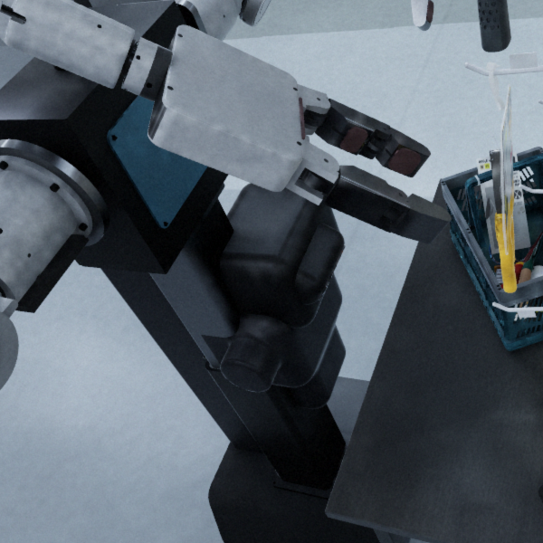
1. Please compute the straight-line distance between the spot at pixel [290, 341] and the yellow pliers near [507, 187]. Reply in plain English.
Approximately 73.7 centimetres.
2. Let me know the depth of the yellow pliers near [507, 187]. Reply in plain English.
It's roughly 55.0 centimetres from the lens.
3. Please identify which of the spot at pixel [394, 482] and the spot at pixel [197, 531] is nearest the camera. Reply in plain English.
That would be the spot at pixel [394, 482].
4. Compute the depth of the spot at pixel [110, 510] in camera coordinates. Reply in plain English.
Roughly 216.9 centimetres from the viewpoint.
5. How far away does the spot at pixel [416, 322] sit from the point where this was shot? Reply in plain English.
That's 119.3 centimetres.
6. Along the viewing direction, how far away is the spot at pixel [80, 132]? Reply in plain English.
84.4 centimetres, roughly.
7. Report the depth value at the spot at pixel [303, 228]. Reply in plain English.
I'd say 117.1 centimetres.
